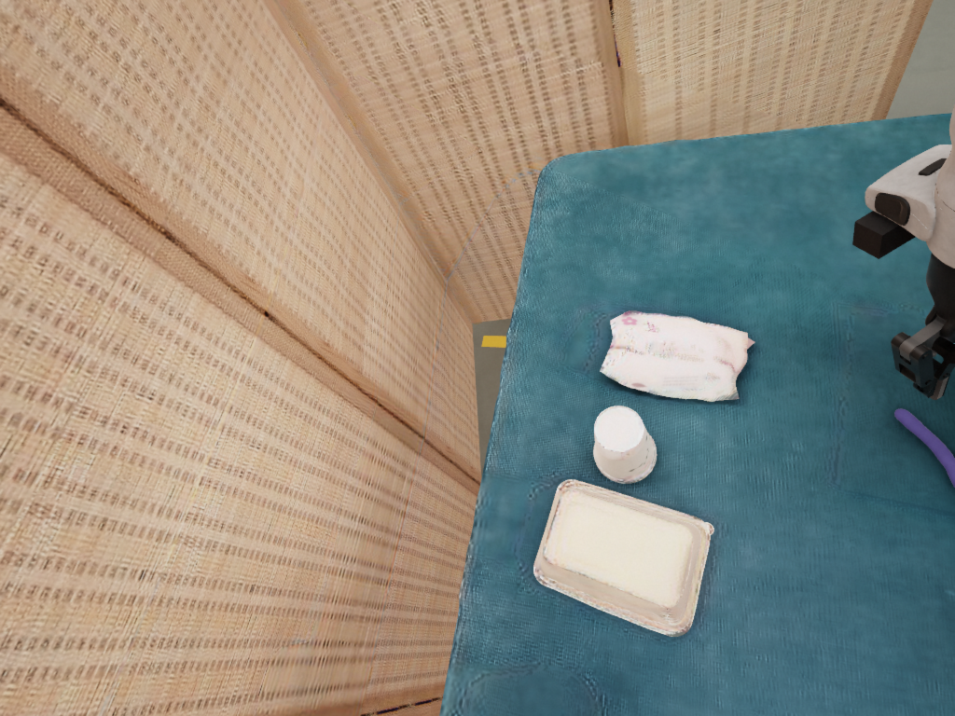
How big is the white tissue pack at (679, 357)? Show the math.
Real size ~ 15.4 cm
Opposite edges: (611, 343), (741, 370)
Size in pixels = sqrt((741 - 611)**2 + (370 - 343)**2) = 133 px
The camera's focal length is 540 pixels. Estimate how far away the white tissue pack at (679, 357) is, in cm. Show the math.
Distance = focal length * real size / size in pixels = 540 * 15.4 / 133 = 62.5 cm
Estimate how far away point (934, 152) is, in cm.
40.8
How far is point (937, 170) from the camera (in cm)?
38.9
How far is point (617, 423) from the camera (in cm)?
58.1
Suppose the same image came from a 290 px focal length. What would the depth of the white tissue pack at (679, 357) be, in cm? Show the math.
Distance = focal length * real size / size in pixels = 290 * 15.4 / 133 = 33.6 cm
